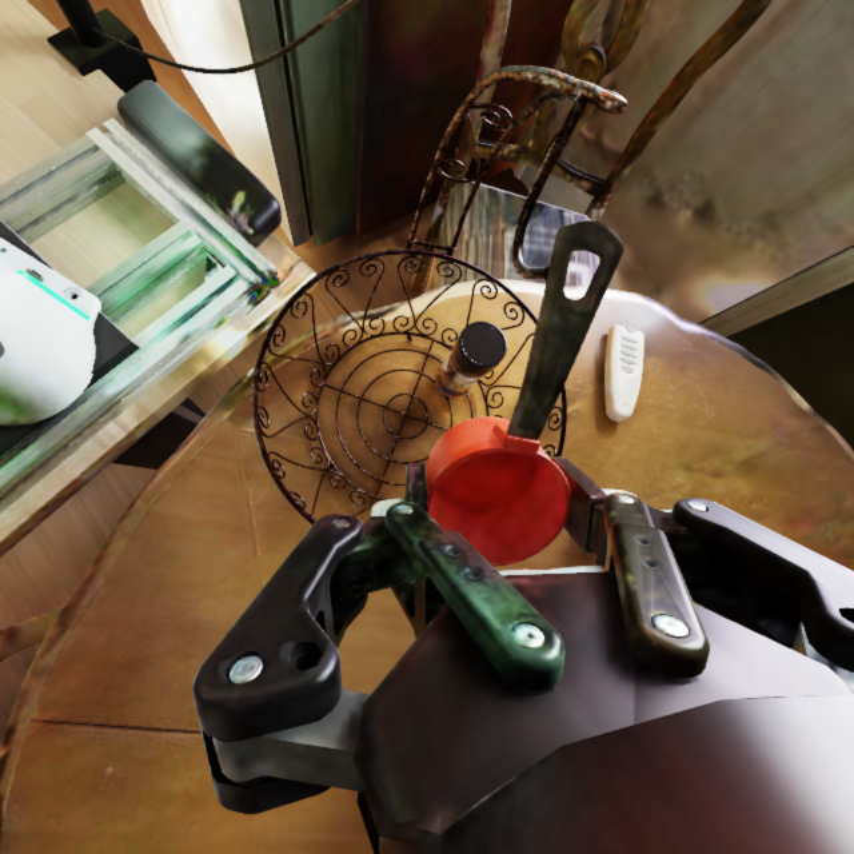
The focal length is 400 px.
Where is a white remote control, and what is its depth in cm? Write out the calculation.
Position in the image: (622, 358)
Edge pixels: (620, 420), (625, 326)
Size in the image = sqrt((625 - 620)^2 + (420 - 326)^2) = 94 px
True size: about 13.2 cm
Distance from the camera = focal length * true size / size in the image = 400 * 13.2 / 94 = 56.2 cm
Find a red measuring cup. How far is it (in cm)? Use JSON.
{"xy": [506, 505], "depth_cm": 18.5}
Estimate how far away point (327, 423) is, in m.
0.473
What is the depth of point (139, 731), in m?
0.388
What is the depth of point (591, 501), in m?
0.130
